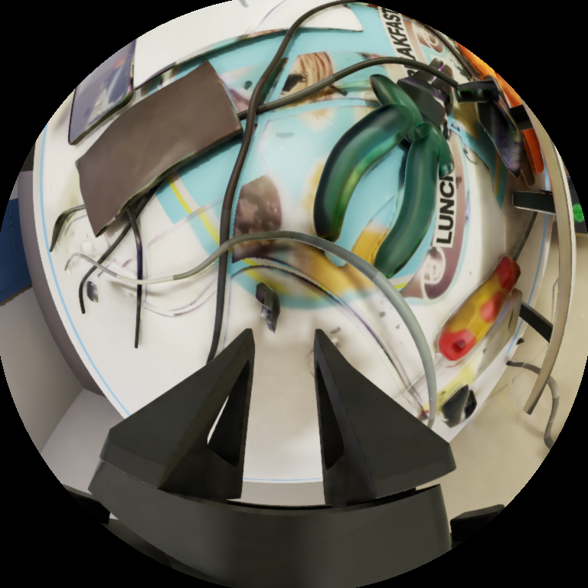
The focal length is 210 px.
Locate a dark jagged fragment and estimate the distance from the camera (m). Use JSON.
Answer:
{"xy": [268, 304], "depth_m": 0.118}

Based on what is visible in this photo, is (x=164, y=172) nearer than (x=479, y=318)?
Yes

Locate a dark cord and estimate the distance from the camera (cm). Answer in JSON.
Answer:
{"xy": [232, 181], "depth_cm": 9.3}

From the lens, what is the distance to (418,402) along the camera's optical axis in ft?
0.470

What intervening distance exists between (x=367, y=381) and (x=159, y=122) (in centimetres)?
15.4

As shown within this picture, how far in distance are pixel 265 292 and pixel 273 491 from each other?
1.484 meters

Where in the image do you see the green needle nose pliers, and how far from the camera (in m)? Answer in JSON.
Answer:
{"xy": [400, 109], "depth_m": 0.063}

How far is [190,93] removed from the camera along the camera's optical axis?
64 mm

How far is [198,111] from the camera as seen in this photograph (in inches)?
2.74

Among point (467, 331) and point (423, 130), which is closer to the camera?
point (423, 130)

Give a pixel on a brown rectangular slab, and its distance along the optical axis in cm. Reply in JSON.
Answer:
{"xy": [168, 122], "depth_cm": 7.0}

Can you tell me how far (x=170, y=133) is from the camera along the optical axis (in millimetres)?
73

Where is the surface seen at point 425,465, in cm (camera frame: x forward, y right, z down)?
(2.3, 2.4, 3.1)

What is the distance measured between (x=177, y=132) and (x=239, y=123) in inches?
1.36

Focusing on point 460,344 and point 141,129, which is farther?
point 460,344

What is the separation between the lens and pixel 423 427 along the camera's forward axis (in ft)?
0.105

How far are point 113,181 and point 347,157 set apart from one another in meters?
0.133

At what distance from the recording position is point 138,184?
0.082m

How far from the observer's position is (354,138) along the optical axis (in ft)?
0.232

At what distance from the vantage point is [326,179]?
0.266ft

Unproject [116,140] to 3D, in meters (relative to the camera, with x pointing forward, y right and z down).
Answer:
(0.068, -0.109, -0.094)
